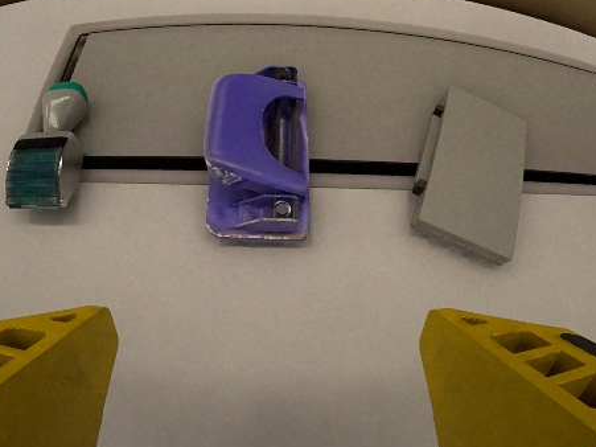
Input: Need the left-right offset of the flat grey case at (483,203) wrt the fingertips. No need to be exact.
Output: 11 centimetres to the right
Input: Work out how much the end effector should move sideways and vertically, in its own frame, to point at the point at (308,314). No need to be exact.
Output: 2 centimetres to the right; 5 centimetres down
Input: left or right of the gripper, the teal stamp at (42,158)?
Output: Left
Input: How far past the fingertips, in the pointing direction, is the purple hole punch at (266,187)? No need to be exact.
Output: 8 centimetres
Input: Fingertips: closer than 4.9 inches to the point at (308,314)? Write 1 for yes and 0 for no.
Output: 1
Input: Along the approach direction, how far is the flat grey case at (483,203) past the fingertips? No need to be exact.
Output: 9 centimetres
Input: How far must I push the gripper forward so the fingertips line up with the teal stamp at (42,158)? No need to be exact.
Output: 9 centimetres
